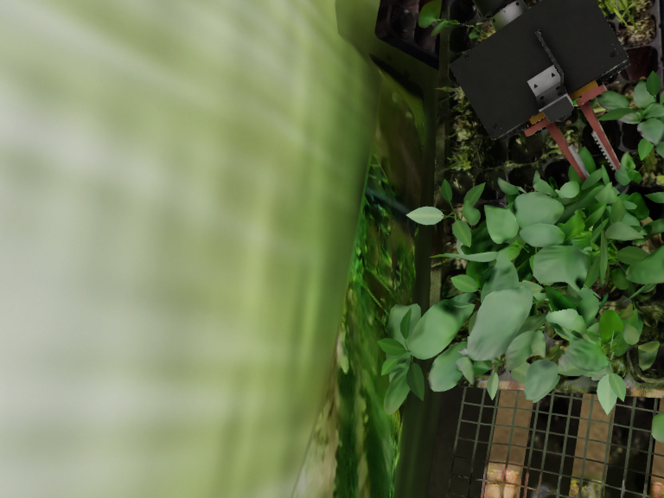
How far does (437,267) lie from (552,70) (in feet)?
0.97

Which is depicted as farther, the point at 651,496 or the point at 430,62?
the point at 430,62

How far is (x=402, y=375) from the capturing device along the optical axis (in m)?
0.70

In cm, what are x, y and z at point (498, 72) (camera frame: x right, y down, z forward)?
(16.1, -17.1, 62.4)

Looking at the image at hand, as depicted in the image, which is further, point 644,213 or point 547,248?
point 644,213

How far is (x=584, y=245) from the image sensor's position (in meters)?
0.56

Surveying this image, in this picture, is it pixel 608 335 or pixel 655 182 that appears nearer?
pixel 608 335

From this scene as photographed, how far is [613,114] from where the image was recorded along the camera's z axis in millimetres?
647

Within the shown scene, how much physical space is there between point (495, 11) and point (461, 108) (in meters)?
0.23

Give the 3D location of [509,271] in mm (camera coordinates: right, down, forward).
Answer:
(170, 21, 619)

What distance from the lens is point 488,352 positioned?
23.38 inches

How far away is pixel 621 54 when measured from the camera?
57.7 cm

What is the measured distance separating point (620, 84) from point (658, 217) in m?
0.17

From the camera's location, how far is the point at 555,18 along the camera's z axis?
0.59m

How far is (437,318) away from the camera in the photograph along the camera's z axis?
67.0 centimetres

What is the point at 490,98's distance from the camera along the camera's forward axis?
0.63 meters

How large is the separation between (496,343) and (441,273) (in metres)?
0.23
